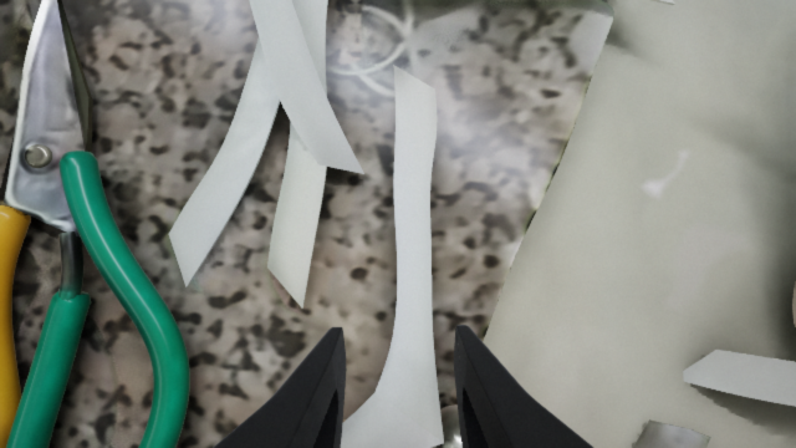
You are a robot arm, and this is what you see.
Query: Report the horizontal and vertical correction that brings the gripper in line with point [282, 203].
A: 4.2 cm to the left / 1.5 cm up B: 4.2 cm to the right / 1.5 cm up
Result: A: 4.2 cm to the left / 1.5 cm up
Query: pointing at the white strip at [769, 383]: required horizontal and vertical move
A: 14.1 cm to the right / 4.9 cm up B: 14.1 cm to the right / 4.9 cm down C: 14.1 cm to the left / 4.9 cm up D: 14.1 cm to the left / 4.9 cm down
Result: B: 14.1 cm to the right / 4.9 cm down
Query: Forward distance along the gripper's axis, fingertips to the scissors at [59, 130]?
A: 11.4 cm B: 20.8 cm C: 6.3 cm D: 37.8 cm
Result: C: 6.3 cm
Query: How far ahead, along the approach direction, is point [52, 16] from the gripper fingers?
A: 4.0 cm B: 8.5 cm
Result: B: 8.5 cm
